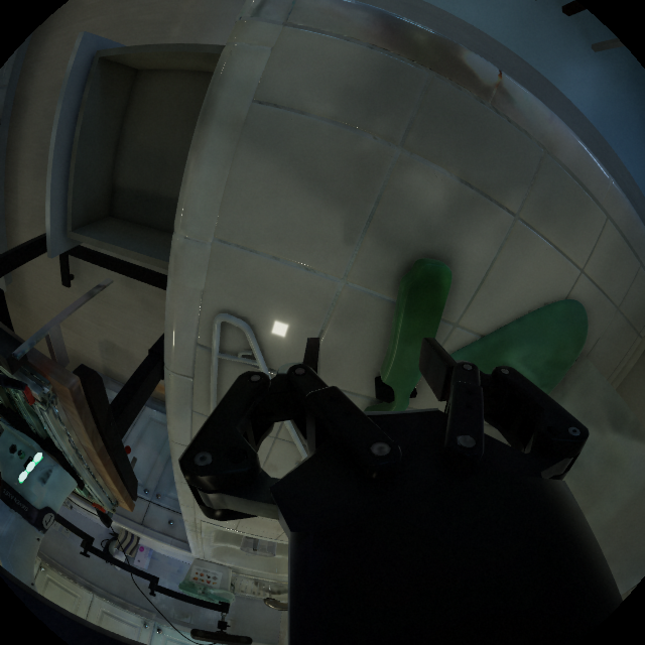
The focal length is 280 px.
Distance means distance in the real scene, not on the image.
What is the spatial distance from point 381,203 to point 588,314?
27.3 cm

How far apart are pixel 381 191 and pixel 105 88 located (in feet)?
1.330

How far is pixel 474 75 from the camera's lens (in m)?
0.127

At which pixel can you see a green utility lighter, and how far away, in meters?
(396, 374), 0.243 meters

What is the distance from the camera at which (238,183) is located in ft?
0.604

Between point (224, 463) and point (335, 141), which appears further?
point (335, 141)

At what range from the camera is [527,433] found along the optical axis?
0.095 meters

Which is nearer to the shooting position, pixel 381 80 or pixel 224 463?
pixel 224 463

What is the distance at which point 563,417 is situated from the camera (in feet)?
0.247

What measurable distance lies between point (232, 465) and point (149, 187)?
0.439 m

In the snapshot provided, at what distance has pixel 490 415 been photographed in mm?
116

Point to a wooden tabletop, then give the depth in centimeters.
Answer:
(93,454), 35.7 centimeters

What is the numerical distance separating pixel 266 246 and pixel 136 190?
1.047 ft

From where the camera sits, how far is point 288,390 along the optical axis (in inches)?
4.49

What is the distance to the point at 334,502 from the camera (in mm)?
61

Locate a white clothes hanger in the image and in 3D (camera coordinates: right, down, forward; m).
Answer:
(228,317), at (-0.082, -0.004, 0.236)

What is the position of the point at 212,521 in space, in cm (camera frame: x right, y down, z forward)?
(-28.2, 50.9, 56.0)

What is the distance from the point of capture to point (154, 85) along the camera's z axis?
0.257m

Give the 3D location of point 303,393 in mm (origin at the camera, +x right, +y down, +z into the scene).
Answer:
(-7, 26, 103)

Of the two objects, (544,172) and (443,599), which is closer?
(443,599)
